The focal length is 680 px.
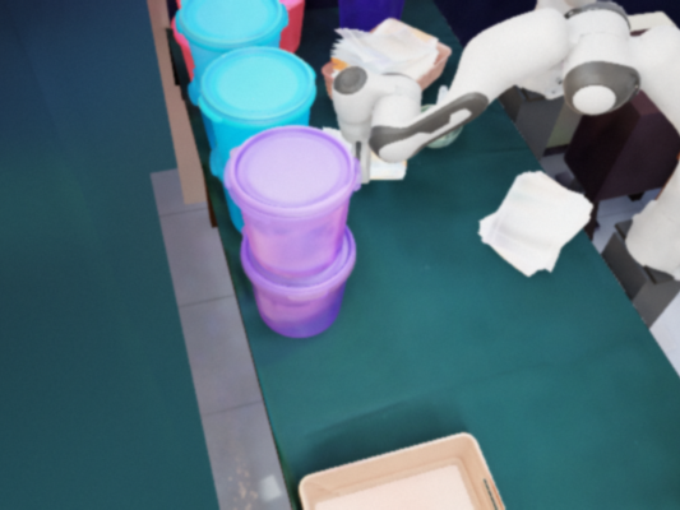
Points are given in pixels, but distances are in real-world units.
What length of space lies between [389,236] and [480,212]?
0.23 m

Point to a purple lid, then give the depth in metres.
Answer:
(305, 156), 1.143 metres

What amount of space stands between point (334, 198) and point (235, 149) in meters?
0.21

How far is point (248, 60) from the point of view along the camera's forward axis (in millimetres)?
1294

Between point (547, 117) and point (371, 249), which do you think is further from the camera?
point (547, 117)

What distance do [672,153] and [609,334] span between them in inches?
42.52

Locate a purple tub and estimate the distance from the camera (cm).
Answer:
(305, 239), 111.8 cm

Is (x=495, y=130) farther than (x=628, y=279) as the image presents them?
Yes

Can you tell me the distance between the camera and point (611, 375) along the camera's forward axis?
4.391ft

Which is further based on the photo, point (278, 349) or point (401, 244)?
point (401, 244)

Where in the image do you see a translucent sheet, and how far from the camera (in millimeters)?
(406, 41), 1763 millimeters

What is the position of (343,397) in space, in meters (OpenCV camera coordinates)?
(0.007, 0.269, 1.286)

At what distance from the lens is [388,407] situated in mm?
1278

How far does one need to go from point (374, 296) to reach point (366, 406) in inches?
9.70

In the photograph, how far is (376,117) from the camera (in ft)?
4.40

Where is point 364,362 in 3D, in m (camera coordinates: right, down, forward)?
(0.047, 0.211, 1.331)

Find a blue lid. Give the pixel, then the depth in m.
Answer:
(266,70), 1.277 m

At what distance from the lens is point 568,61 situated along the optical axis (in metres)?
1.15

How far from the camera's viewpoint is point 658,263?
1.48 m

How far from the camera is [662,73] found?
1.11 m

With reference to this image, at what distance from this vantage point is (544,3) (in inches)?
65.89
